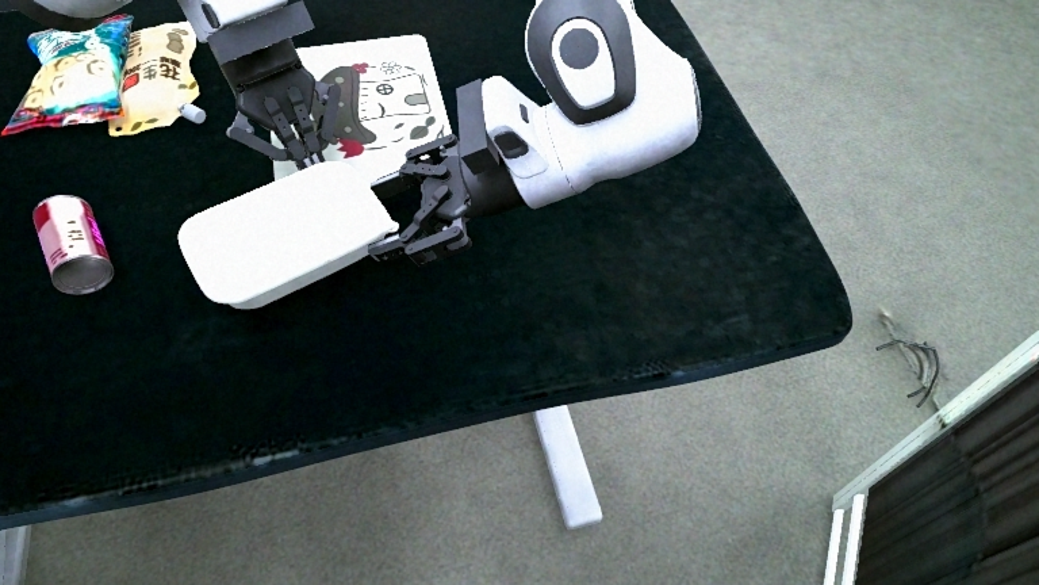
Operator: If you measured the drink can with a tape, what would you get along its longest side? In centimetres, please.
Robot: 10.0 cm
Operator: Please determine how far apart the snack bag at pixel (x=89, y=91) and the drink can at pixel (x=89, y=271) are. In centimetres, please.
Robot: 26.4 cm
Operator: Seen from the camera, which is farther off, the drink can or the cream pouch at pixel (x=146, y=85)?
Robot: the cream pouch
